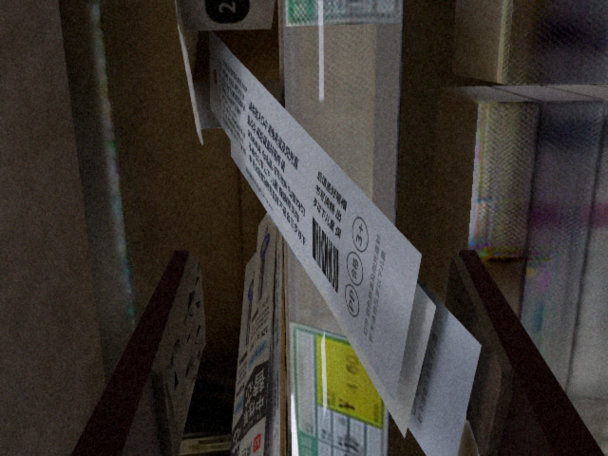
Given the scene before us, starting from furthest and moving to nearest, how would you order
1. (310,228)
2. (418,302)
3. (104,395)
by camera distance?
(310,228) → (418,302) → (104,395)

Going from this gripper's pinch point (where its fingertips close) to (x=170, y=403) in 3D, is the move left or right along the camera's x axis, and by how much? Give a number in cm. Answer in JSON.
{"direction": "left", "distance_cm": 2.8}

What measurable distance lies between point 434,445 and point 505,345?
3.0 cm

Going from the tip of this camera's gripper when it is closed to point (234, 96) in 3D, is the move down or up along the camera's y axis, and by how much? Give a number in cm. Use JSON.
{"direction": "up", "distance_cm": 6.4}

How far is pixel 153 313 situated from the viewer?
11.4 centimetres

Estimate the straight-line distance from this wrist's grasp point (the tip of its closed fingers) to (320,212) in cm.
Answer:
2.1

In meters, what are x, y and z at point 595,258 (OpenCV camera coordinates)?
(0.142, 0.015, 0.298)

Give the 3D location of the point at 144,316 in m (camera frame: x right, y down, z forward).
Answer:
(-0.030, 0.016, 0.113)

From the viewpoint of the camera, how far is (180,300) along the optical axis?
0.391 feet

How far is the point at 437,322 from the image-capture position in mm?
116

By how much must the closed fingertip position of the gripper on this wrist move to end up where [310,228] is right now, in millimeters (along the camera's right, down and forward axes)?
(-3, -16, 18)

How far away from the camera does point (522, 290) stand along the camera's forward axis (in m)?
0.30

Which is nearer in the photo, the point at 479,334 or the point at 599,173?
the point at 479,334

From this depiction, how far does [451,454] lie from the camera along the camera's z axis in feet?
0.38

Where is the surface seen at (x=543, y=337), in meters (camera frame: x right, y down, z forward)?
(0.123, 0.056, 0.312)

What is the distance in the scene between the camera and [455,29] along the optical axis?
0.36m

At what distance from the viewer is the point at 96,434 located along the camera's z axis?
0.287ft

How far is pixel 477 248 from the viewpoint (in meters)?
0.30

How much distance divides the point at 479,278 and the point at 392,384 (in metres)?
0.03

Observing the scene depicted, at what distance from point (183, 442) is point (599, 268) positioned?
345 mm

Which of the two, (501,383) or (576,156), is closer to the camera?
(501,383)

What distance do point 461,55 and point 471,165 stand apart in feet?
0.30

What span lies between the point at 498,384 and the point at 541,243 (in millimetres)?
211

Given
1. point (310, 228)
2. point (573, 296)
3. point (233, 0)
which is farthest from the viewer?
point (573, 296)

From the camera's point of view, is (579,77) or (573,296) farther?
(573,296)

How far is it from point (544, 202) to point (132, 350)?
0.775 feet

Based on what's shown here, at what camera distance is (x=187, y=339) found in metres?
0.12
